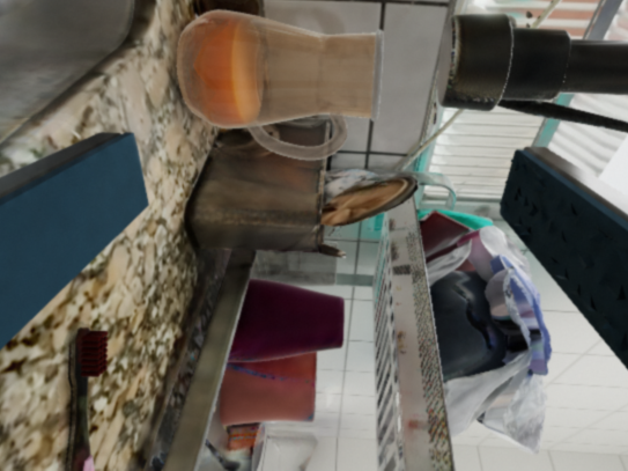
Estimate the distance between the fingertips and the orange juice jug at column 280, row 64.
Answer: My estimate: 23.6 centimeters.
distance left right from fingers to the brown spoon at column 367, row 203?
Answer: I'd say 2.9 centimeters right.
How far laterally do the gripper fingers have to travel to be aligned with the steel dish drying rack at column 408, row 264?
Answer: 8.4 centimeters right, more or less.
Side offset from my fingertips to the spot at pixel column 462, row 58?
Answer: Looks like 6.4 centimeters right.
Along the approach vector, what's the offset from the TCP to the toothbrush?
Answer: About 6.1 centimeters along the axis.
Which way is the black sink faucet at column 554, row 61 from the gripper, left or right?
Answer: Right!
